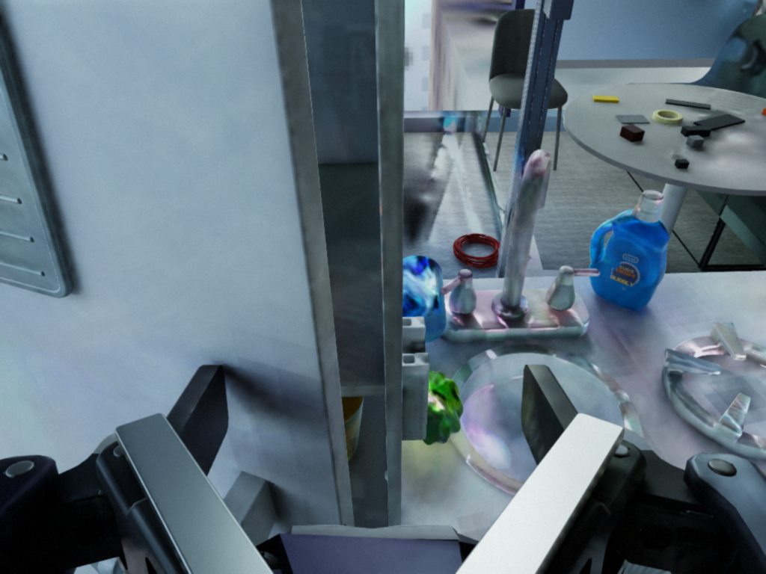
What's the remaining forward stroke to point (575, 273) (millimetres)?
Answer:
350 mm.
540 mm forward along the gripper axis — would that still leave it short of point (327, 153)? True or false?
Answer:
False.
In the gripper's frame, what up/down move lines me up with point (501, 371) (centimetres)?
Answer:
Down 17.8 cm.
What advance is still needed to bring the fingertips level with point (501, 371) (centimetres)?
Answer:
32.4 cm.
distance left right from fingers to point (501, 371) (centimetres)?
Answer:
Right 11.9 cm.
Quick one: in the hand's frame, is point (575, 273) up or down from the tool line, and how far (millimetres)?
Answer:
Down 85 mm.
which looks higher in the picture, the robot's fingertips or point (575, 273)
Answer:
Point (575, 273).
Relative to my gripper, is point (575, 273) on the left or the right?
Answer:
Right.
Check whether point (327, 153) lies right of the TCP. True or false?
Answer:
False.
